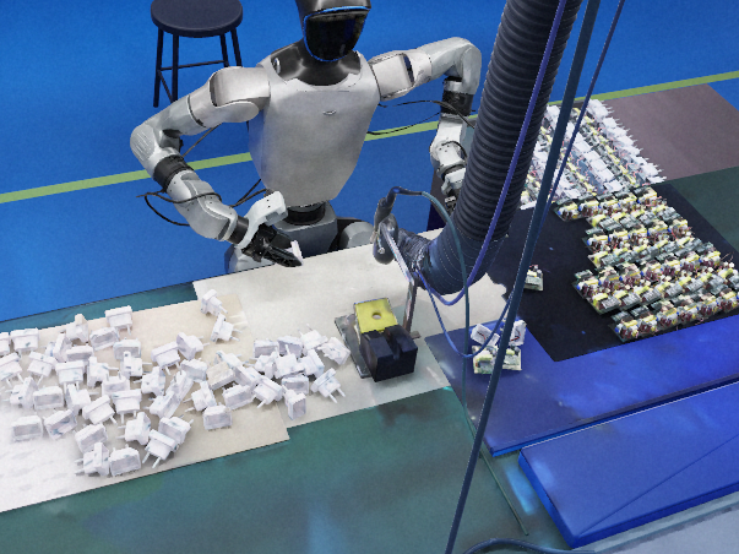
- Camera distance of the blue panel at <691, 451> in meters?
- Approx. 1.42m.
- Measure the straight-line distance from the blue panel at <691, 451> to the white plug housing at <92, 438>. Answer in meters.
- Approx. 0.93m.
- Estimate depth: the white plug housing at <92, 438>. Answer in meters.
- Approx. 1.37m.
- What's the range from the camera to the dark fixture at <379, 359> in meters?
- Approx. 1.46m.
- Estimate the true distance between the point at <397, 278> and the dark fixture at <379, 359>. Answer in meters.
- Approx. 0.27m.
